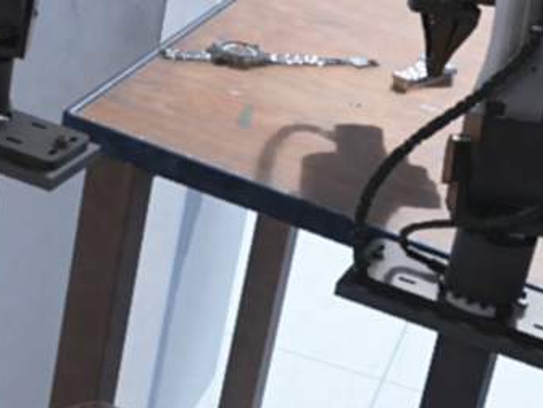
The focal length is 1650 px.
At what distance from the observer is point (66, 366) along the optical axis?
163.3cm

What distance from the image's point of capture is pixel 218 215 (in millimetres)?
2287

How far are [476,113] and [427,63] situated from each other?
1.154 ft

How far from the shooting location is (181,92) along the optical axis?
1.605m

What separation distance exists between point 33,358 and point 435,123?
3.584 ft

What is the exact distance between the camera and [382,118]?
1641 millimetres

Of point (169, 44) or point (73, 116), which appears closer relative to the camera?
point (73, 116)

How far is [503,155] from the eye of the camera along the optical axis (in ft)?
4.012

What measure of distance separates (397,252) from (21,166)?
313 millimetres

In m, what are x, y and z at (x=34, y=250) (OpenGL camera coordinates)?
(-0.301, -0.059, -2.126)

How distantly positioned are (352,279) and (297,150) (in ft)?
0.898

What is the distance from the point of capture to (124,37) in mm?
1977

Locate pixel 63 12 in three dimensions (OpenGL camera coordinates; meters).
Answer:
(-0.250, 0.230, -1.987)

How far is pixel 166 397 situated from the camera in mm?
2299

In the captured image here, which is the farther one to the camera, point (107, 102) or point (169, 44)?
point (169, 44)

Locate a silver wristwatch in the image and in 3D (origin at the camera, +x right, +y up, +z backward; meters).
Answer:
(232, 52), at (-0.040, 0.156, -1.700)

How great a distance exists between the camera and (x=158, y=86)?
160.9 centimetres
